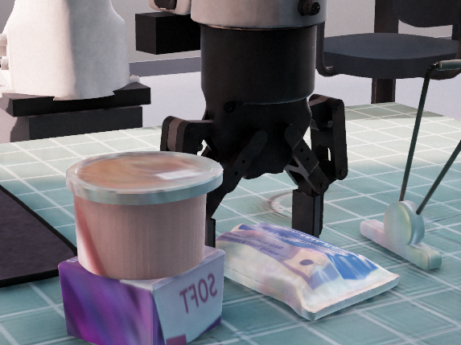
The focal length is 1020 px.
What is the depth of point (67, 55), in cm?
118.1
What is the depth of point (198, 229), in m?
0.558
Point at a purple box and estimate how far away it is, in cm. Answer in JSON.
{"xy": [129, 325], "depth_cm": 55.2}
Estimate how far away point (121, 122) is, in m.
1.216
